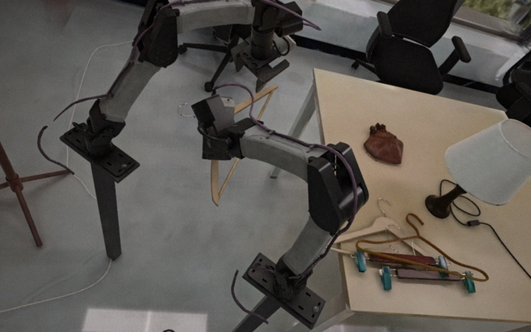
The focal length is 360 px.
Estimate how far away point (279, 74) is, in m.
2.63
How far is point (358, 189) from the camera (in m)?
0.61
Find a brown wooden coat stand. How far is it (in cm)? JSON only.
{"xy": [10, 176], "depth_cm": 139.6}
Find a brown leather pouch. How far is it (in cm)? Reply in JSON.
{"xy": [380, 139], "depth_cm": 130.9}
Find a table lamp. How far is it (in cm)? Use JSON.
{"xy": [478, 169], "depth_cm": 98.2}
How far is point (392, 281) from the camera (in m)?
1.00
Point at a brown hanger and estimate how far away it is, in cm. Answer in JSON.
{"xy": [385, 256], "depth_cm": 99.8}
